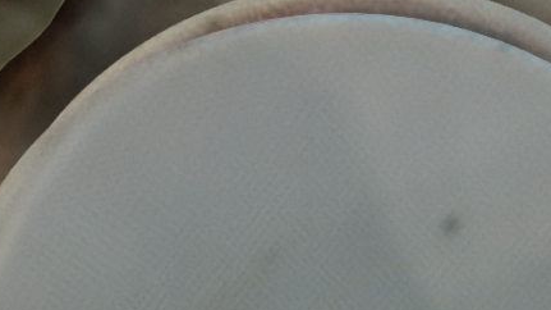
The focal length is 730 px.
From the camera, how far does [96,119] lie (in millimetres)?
127

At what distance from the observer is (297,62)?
122 mm

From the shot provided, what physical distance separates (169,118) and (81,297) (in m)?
0.034

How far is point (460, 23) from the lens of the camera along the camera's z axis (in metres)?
0.131

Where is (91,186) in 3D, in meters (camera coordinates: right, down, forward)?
(-0.030, 0.005, 0.127)

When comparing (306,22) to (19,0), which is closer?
(306,22)

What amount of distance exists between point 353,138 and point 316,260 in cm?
2.1

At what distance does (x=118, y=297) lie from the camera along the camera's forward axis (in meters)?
0.127

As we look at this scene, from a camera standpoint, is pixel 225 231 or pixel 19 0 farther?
pixel 19 0

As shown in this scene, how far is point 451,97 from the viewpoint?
0.119 m

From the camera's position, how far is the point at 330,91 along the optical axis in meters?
0.121

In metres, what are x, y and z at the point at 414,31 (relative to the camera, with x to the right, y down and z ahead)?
(0.023, -0.020, 0.119)

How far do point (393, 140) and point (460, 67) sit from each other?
16 mm

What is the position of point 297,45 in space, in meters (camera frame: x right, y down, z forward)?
(0.004, -0.018, 0.122)

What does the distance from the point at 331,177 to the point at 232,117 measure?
19mm

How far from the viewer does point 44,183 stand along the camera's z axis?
5.04 inches

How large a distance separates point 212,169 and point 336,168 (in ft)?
0.067

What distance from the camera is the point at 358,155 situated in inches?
4.76

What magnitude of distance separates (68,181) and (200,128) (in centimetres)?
2.4

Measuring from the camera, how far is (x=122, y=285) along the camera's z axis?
12.7 centimetres
